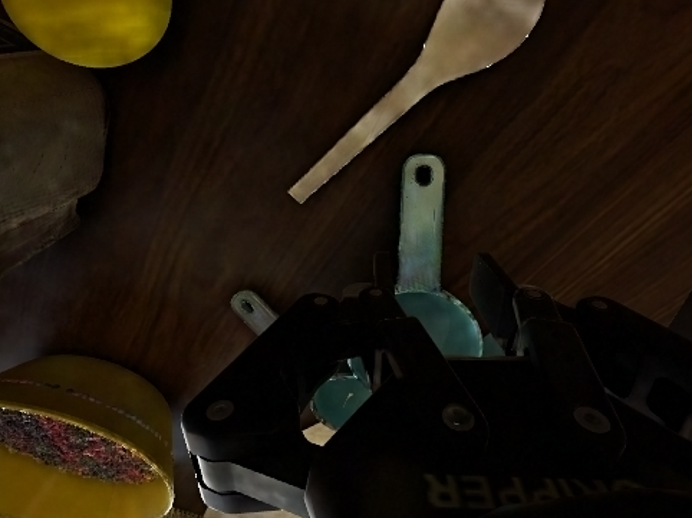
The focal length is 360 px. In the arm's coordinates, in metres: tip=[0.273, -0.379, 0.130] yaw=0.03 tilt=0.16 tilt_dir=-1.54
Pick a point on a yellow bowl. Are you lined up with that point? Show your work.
Yellow bowl: at (128, 508)
Going straight down, the gripper lands at: (420, 234)
Offset right in the picture: about -0.227 m
Offset up in the picture: about -0.247 m
Picture right, in the arm's axes = (cos(yaw), sin(yaw)) = (cos(0.03), sin(0.03)) = (1.000, 0.030)
Picture up, in the arm's axes = (-sin(yaw), cos(yaw)) = (-0.030, 1.000)
Move = offset right * picture right + offset up * picture up = -0.227 * (1.000, 0.030) + (-0.247) * (-0.030, 1.000) = (-0.220, -0.254) m
Goal = tip + move = (0.273, -0.379) + (-0.220, -0.254) = (0.053, -0.633) m
Length of the move = sqrt((-0.220)^2 + (-0.254)^2) = 0.336 m
Lined up (within 0.02 m)? 0.336 >= 0.02, so no
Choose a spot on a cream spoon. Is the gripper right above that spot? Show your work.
Cream spoon: at (463, 42)
Going straight down, the gripper lands at: (420, 234)
Offset right in the picture: about 0.013 m
Offset up in the picture: about 0.089 m
Picture right, in the arm's axes = (cos(yaw), sin(yaw)) = (cos(0.03), sin(0.03)) = (1.000, 0.030)
Picture up, in the arm's axes = (-sin(yaw), cos(yaw)) = (-0.030, 1.000)
Move = offset right * picture right + offset up * picture up = 0.013 * (1.000, 0.030) + 0.089 * (-0.030, 1.000) = (0.010, 0.089) m
Goal = tip + move = (0.273, -0.379) + (0.010, 0.089) = (0.283, -0.290) m
Length of the move = sqrt(0.010^2 + 0.089^2) = 0.090 m
Lined up (within 0.02 m)? 0.090 >= 0.02, so no
